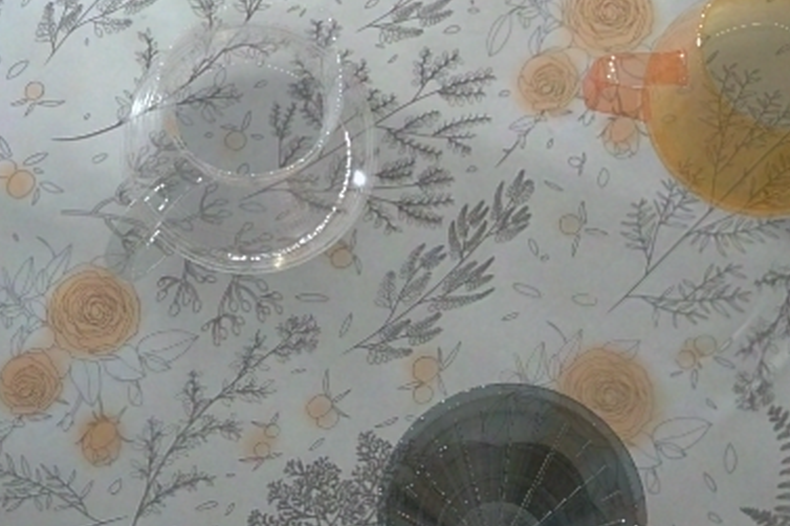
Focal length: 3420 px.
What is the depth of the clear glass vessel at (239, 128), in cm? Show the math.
True span ≈ 11.8 cm
Endpoints: (239, 2), (239, 274)
Apparent span = 274 − 2 = 272 px
Distance = focal length × true span / apparent span = 3420 × 11.8 / 272 = 148.4 cm
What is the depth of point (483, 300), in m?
1.45
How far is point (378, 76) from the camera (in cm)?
148.2
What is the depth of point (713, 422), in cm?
144.0
